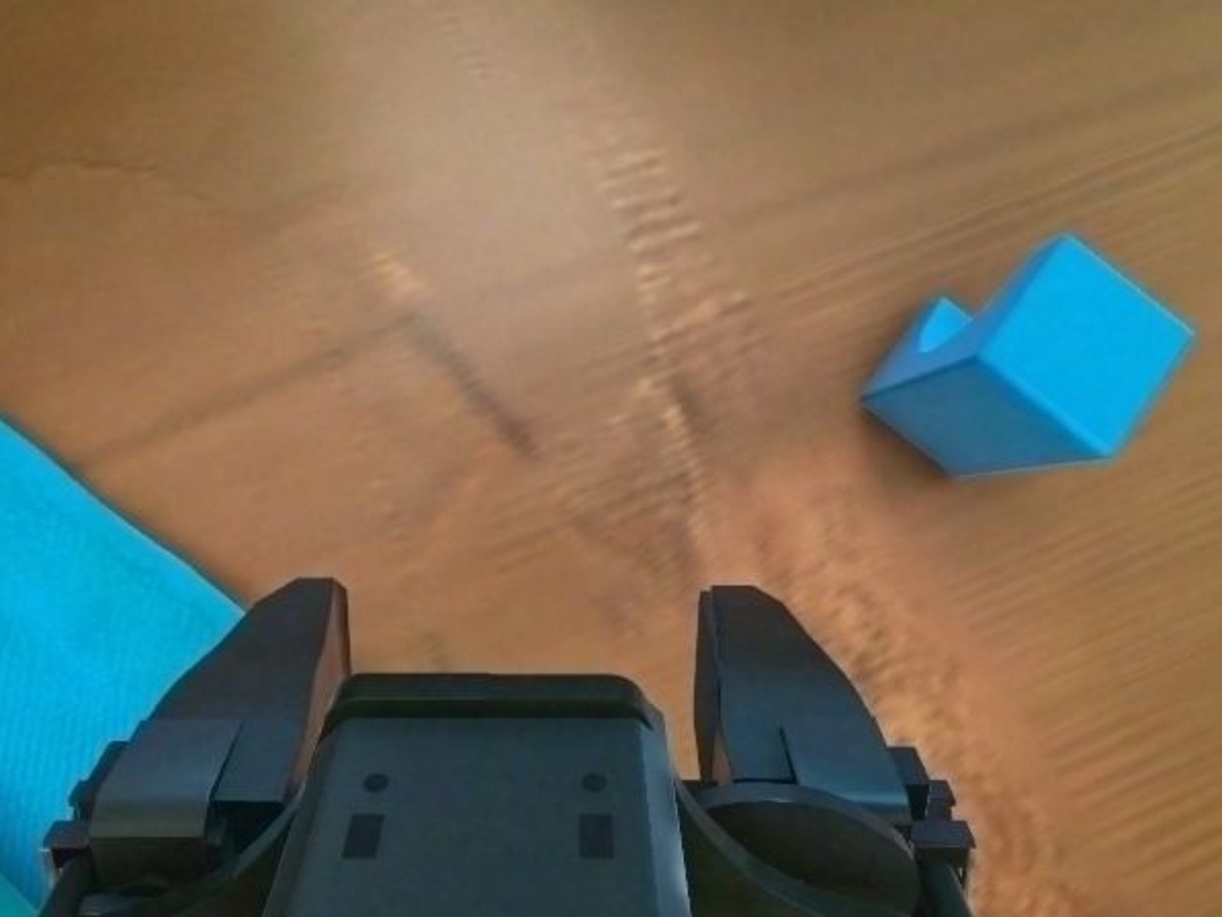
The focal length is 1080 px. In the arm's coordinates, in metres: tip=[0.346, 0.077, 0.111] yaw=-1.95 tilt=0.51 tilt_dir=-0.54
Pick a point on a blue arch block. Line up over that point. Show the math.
Blue arch block: at (1102, 348)
Where the gripper would land: (505, 603)
Offset right in the image: about 0.104 m
Offset up in the image: about 0.048 m
Image right, in the arm's axes = (cos(yaw), sin(yaw)) = (cos(-1.95), sin(-1.95)) = (-0.370, -0.929)
Image up, in the arm's axes = (-sin(yaw), cos(yaw)) = (0.929, -0.370)
Move = offset right * image right + offset up * image up = 0.104 * (-0.370, -0.929) + 0.048 * (0.929, -0.370) = (0.006, -0.114) m
New position = tip + move = (0.346, 0.077) + (0.006, -0.114) = (0.352, -0.037) m
Distance to move = sqrt(0.006^2 + (-0.114)^2) = 0.114 m
Lined up before moving (within 0.02 m)? 0.114 >= 0.02, so no
